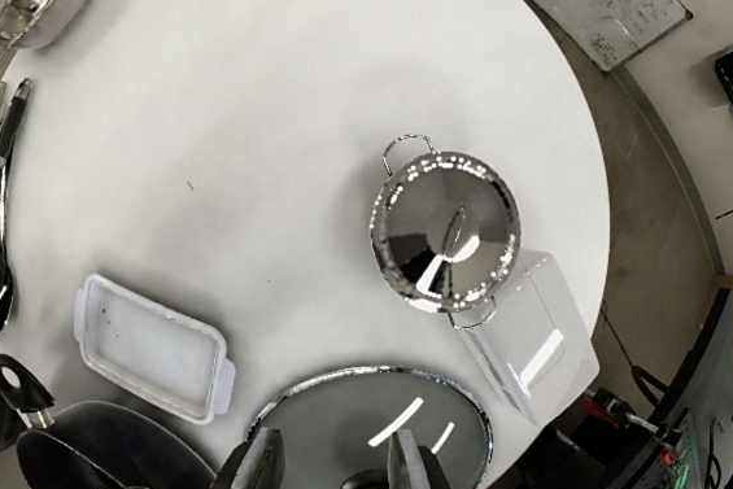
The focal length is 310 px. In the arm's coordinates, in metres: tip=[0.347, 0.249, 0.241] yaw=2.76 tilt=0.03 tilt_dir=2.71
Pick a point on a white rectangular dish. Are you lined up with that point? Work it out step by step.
White rectangular dish: at (110, 313)
Where the gripper would land: (336, 331)
Offset right in the image ≈ -0.221 m
Offset up in the image ≈ 0.000 m
Image right, in the arm's axes = (cos(yaw), sin(yaw)) = (cos(2.76), sin(2.76)) = (-0.928, 0.372)
Image up, in the arm's axes = (-sin(yaw), cos(yaw)) = (-0.372, -0.928)
Move = offset right · image right + offset up · image up = -0.221 · (-0.928, 0.372) + 0.000 · (-0.372, -0.928) = (0.205, -0.082) m
Goal = tip + move = (0.347, 0.249) + (0.205, -0.082) = (0.552, 0.167) m
Length of the move = √(0.205² + (-0.082)²) = 0.221 m
Lined up (within 0.02 m)? 0.221 ≥ 0.02, so no
